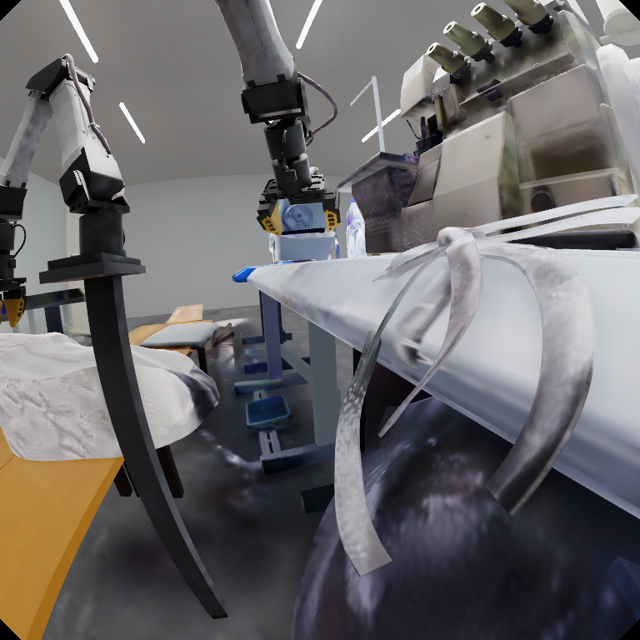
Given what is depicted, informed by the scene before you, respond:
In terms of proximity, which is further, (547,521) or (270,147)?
(270,147)

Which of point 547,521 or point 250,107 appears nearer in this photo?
point 547,521

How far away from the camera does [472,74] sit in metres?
0.194

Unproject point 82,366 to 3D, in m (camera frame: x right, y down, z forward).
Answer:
(-0.507, 0.098, 0.498)

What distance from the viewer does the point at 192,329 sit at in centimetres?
140.1

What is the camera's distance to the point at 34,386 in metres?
0.349

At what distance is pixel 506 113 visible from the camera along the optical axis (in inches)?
6.08

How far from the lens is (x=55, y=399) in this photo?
366 mm

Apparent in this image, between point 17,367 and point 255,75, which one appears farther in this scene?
point 17,367

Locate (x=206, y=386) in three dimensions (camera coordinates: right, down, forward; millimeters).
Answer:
(-254, 148, 632)

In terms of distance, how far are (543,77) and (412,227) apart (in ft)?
0.602

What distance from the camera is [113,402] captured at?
1.072ft

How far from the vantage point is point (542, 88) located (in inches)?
4.90

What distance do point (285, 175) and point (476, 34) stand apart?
320 mm

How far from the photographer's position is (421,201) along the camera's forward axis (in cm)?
24.6

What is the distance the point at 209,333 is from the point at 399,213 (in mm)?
1231

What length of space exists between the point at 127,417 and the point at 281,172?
0.415 meters
